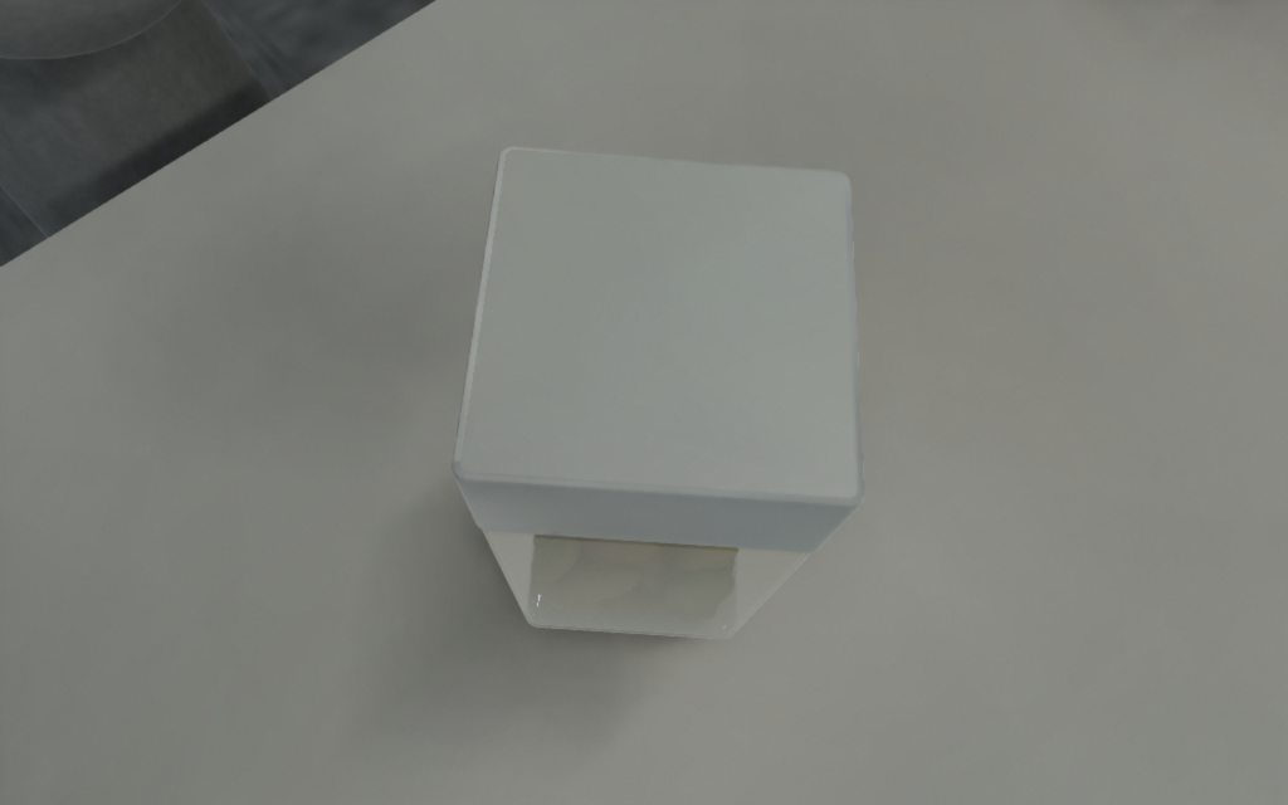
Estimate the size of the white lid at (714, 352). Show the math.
Real span: about 5.6 cm
Opposite edges: (471, 336), (858, 362)
Span in the image = sqrt((858 - 471)^2 + (362 - 336)^2) = 388 px
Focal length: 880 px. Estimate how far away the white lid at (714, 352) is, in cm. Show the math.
Depth = focal length * real span / span in the image = 880 * 5.6 / 388 = 12.7 cm
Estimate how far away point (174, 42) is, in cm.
52.0
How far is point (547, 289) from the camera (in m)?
0.131
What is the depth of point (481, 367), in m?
0.126
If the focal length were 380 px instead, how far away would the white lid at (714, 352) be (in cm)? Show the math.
Depth = focal length * real span / span in the image = 380 * 5.6 / 388 = 5.5 cm
